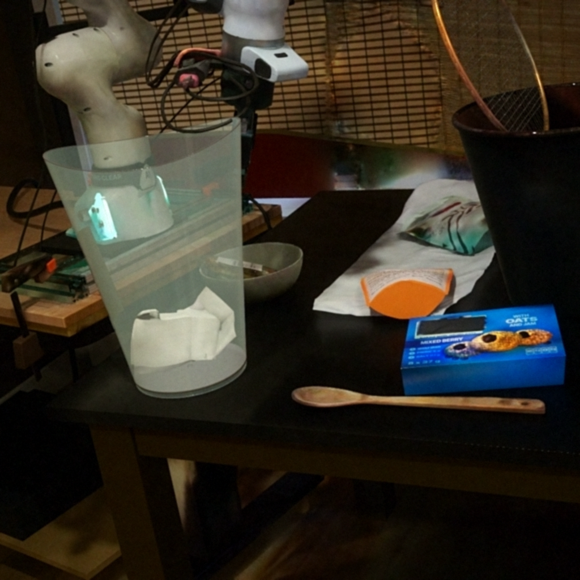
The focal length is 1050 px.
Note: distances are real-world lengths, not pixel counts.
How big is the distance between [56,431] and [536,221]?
1602 millimetres

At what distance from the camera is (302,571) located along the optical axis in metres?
2.24

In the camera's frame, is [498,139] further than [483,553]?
No

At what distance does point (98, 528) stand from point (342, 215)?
91.5 cm

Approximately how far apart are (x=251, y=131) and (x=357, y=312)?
11.86 inches

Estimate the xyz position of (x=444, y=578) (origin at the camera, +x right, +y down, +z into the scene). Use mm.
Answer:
(317, 589, 2142)

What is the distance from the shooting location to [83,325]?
179.3 centimetres

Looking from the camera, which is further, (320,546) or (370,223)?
(320,546)

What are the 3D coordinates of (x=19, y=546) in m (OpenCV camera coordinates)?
(-0.597, 0.566, 2.315)

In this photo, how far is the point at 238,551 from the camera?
2.23m

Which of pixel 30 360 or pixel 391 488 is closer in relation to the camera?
pixel 30 360

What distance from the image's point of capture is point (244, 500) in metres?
2.53

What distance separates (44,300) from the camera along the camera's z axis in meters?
1.85

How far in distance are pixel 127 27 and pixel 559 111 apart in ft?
2.60

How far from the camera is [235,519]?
223.1cm

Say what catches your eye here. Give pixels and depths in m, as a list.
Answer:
- wooden spoon (494,404): 1.210 m
- blue snack box (498,335): 1.307 m
- pouch (457,230): 1.719 m
- clear bin (166,250): 1.288 m
- badminton racket (533,69): 1.518 m

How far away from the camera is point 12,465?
2.48 m

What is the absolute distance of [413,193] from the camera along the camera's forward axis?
193.2 centimetres
